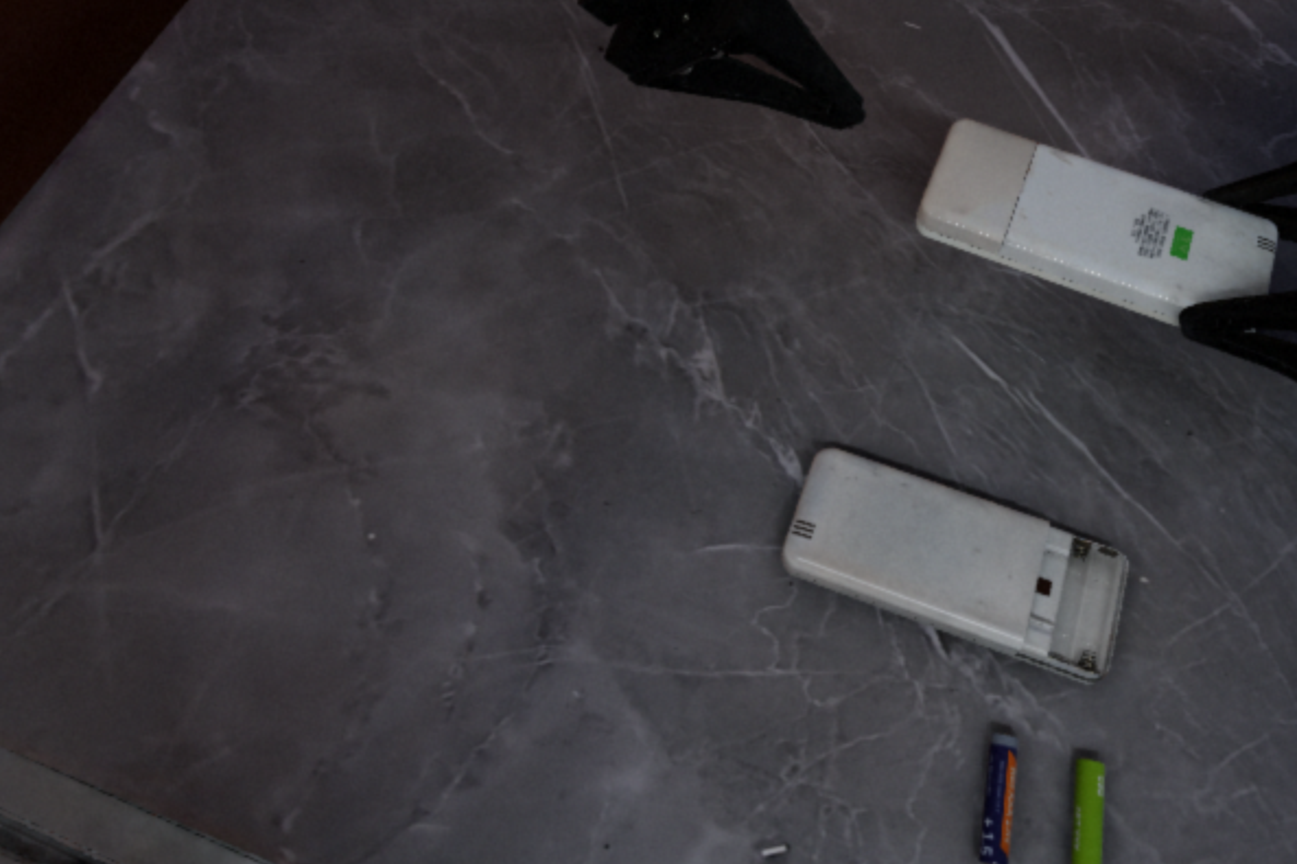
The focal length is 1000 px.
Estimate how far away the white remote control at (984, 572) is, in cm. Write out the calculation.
Actual size ≈ 13.0 cm
Opposite edges: (798, 503), (1117, 621)
Size in pixels = sqrt((1117 - 798)^2 + (621 - 503)^2) = 340 px
Depth = focal length * actual size / size in pixels = 1000 * 13.0 / 340 = 38.2 cm
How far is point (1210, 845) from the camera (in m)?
0.357
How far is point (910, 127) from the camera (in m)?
0.504
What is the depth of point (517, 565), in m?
0.403
